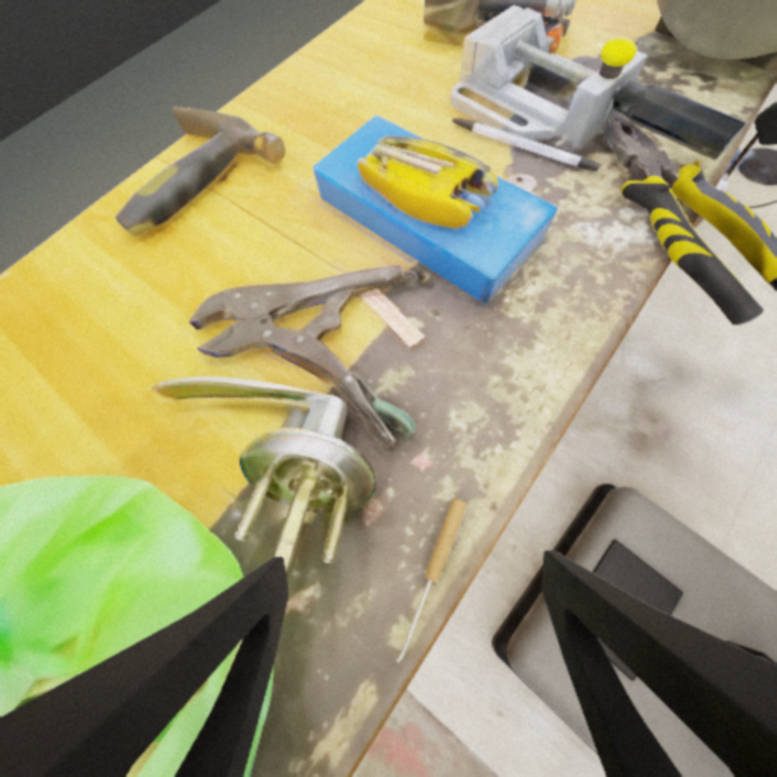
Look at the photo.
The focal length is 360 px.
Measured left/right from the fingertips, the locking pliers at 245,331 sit 4.4 inches left.
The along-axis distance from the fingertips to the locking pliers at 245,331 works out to 6.3 inches.
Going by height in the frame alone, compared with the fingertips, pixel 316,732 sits lower.
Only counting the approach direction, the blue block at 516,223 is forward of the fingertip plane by 7.3 inches.
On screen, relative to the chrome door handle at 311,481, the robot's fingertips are lower.
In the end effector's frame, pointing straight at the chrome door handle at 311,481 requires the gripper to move down.
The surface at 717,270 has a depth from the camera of 9.5 inches.
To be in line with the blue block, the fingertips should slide 3.0 inches right.
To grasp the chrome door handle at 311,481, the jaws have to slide left.
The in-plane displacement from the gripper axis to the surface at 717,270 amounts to 8.1 inches right and 3.7 inches up.
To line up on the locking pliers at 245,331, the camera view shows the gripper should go up.
